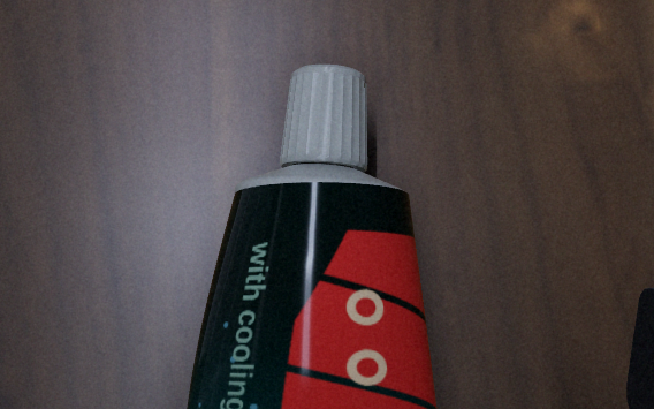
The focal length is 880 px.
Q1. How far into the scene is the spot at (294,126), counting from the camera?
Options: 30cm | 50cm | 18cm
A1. 18cm

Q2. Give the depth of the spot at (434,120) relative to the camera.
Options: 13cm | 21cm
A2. 21cm

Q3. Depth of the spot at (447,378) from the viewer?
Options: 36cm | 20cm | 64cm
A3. 20cm

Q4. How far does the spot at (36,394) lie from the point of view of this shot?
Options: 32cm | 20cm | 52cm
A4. 20cm

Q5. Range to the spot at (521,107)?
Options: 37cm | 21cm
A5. 21cm

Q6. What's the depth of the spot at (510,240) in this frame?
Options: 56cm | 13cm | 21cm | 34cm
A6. 21cm

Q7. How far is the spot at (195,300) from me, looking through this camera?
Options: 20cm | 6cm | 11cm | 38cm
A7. 20cm

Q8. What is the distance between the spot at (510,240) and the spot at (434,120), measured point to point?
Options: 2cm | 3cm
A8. 3cm

